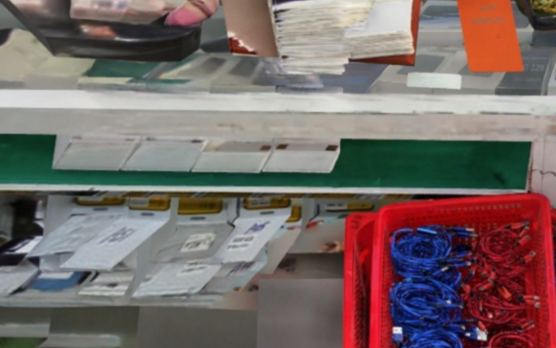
### how far away is the orange card at pixel 484,18 from the camera in this shot
(Unit: m)
3.45 m

### How far is the spot at pixel 189,23 from the orange card at pixel 484,18? (Unit: m)
0.40 m

### I need to know if the spot at pixel 14,212 is closer than 5.3 m to the camera. Answer yes or no.
Yes

### What's the camera's distance to the spot at pixel 245,36? (Unit: m)
3.44 m

